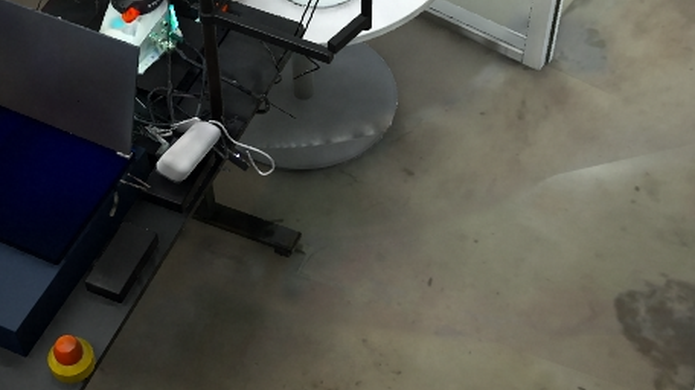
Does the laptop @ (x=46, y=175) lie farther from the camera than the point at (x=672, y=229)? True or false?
False.
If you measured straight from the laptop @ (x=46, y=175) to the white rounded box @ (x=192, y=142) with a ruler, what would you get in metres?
Around 0.30 m.
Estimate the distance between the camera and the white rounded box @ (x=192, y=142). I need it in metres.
Around 2.51 m.
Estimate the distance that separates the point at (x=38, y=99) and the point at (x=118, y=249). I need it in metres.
Around 0.35 m.
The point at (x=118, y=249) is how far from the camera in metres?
Around 2.48 m.
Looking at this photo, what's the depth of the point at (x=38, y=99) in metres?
Around 2.53 m.
